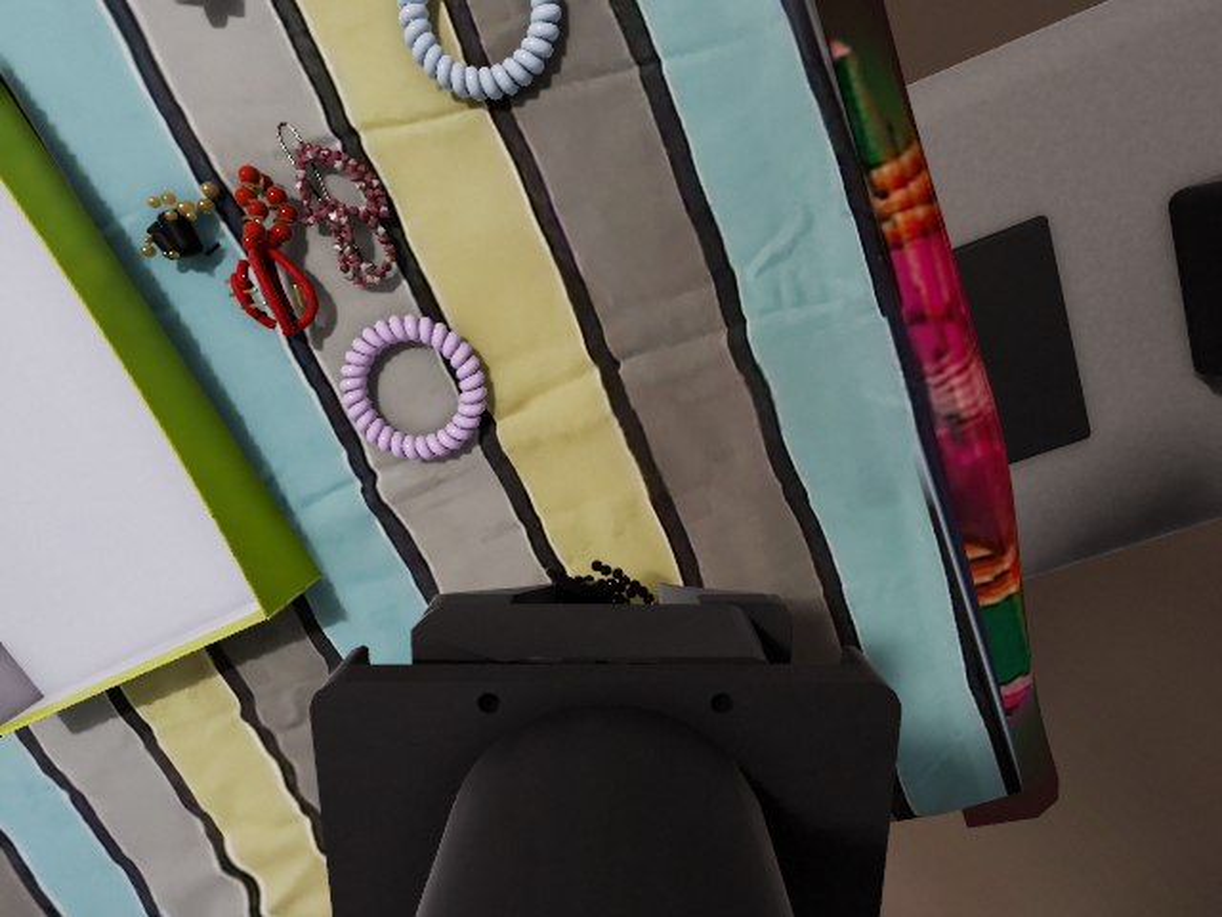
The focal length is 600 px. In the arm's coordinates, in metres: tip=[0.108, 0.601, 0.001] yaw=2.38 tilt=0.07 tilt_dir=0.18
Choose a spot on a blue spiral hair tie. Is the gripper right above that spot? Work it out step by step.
Blue spiral hair tie: at (457, 81)
Going straight down, the gripper lands at: (612, 555)
Gap right in the picture ≈ -0.050 m
Gap up in the picture ≈ 0.170 m
Picture right, in the arm's axes = (cos(yaw), sin(yaw)) = (cos(2.38), sin(2.38)) = (-0.724, 0.690)
Picture up, in the arm's axes = (-sin(yaw), cos(yaw)) = (-0.690, -0.724)
Move = gap right * picture right + gap up * picture up = -0.050 * (-0.724, 0.690) + 0.170 * (-0.690, -0.724) = (-0.081, -0.158) m
New position = tip + move = (0.108, 0.601) + (-0.081, -0.158) = (0.027, 0.443) m
Length of the move = sqrt((-0.081)^2 + (-0.158)^2) = 0.178 m
Lined up (within 0.02 m)? 0.178 >= 0.02, so no
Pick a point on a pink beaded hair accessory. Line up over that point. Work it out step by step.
Pink beaded hair accessory: at (356, 170)
Going straight down, the gripper lands at: (612, 555)
Gap right in the picture ≈ -0.089 m
Gap up in the picture ≈ 0.144 m
Picture right, in the arm's axes = (cos(yaw), sin(yaw)) = (cos(2.38), sin(2.38)) = (-0.724, 0.690)
Picture up, in the arm's axes = (-sin(yaw), cos(yaw)) = (-0.690, -0.724)
Move = gap right * picture right + gap up * picture up = -0.089 * (-0.724, 0.690) + 0.144 * (-0.690, -0.724) = (-0.035, -0.166) m
New position = tip + move = (0.108, 0.601) + (-0.035, -0.166) = (0.073, 0.435) m
Length of the move = sqrt((-0.035)^2 + (-0.166)^2) = 0.170 m
Already lined up (within 0.02 m)? 0.170 >= 0.02, so no
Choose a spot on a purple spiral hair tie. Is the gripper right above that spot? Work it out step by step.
Purple spiral hair tie: at (356, 396)
Going straight down, the gripper lands at: (612, 555)
Gap right in the picture ≈ -0.096 m
Gap up in the picture ≈ 0.066 m
Picture right, in the arm's axes = (cos(yaw), sin(yaw)) = (cos(2.38), sin(2.38)) = (-0.724, 0.690)
Picture up, in the arm's axes = (-sin(yaw), cos(yaw)) = (-0.690, -0.724)
Move = gap right * picture right + gap up * picture up = -0.096 * (-0.724, 0.690) + 0.066 * (-0.690, -0.724) = (0.024, -0.114) m
New position = tip + move = (0.108, 0.601) + (0.024, -0.114) = (0.132, 0.487) m
Length of the move = sqrt(0.024^2 + (-0.114)^2) = 0.116 m
Lined up (within 0.02 m)? 0.116 >= 0.02, so no
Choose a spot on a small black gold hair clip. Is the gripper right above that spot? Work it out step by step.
Small black gold hair clip: at (180, 228)
Going straight down, the gripper lands at: (612, 555)
Gap right in the picture ≈ -0.151 m
Gap up in the picture ≈ 0.125 m
Picture right, in the arm's axes = (cos(yaw), sin(yaw)) = (cos(2.38), sin(2.38)) = (-0.724, 0.690)
Picture up, in the arm's axes = (-sin(yaw), cos(yaw)) = (-0.690, -0.724)
Move = gap right * picture right + gap up * picture up = -0.151 * (-0.724, 0.690) + 0.125 * (-0.690, -0.724) = (0.023, -0.195) m
New position = tip + move = (0.108, 0.601) + (0.023, -0.195) = (0.131, 0.406) m
Length of the move = sqrt(0.023^2 + (-0.195)^2) = 0.196 m
Lined up (within 0.02 m)? 0.196 >= 0.02, so no
